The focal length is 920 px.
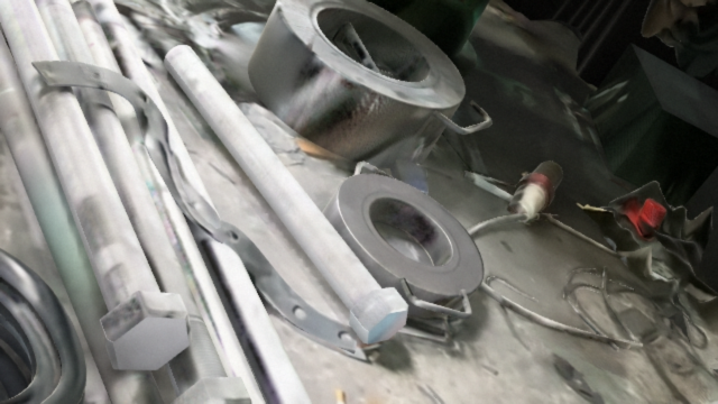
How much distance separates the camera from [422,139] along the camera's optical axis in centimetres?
172.6

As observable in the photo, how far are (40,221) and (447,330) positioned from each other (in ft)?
2.027

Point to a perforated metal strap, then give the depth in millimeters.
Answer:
[153, 122], 1363 millimeters

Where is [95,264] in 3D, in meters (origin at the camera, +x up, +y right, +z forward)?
(-0.072, -0.304, 1.065)

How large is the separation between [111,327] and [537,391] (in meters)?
0.701

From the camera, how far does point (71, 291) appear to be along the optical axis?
109.9 centimetres

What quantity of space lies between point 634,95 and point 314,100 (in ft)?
3.031

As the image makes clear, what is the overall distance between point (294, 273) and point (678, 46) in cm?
142.4

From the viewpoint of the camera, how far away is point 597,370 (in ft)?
5.005

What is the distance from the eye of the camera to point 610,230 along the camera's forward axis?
193.9 centimetres

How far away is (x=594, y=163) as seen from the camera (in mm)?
2208

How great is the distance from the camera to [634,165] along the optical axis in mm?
2141

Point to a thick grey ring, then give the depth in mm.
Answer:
(357, 113), 1636 mm

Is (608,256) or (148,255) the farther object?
(608,256)

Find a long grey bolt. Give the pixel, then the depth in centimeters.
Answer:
(138, 342), 98.9 centimeters

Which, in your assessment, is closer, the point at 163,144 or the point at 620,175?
the point at 163,144

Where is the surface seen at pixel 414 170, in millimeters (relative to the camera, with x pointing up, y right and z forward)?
(60, 104, 1725)

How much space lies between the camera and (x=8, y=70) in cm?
135.1

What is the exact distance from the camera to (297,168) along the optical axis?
1585mm

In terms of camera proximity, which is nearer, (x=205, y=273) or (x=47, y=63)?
(x=205, y=273)
